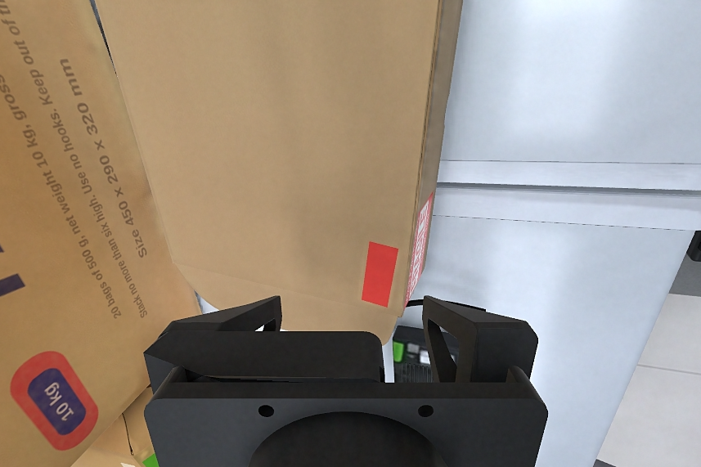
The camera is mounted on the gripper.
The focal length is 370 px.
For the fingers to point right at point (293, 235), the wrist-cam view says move up.
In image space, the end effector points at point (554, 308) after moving down.
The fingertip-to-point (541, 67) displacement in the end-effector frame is 11.5 centimetres right, 12.0 centimetres up and 8.2 centimetres forward.
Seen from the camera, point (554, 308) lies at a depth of 30.7 centimetres.
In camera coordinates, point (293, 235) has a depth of 26.1 centimetres.
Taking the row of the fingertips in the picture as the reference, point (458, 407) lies below it.
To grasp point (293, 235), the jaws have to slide left.
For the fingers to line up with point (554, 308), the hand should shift 16.6 centimetres right.
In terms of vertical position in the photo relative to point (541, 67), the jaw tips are further down.
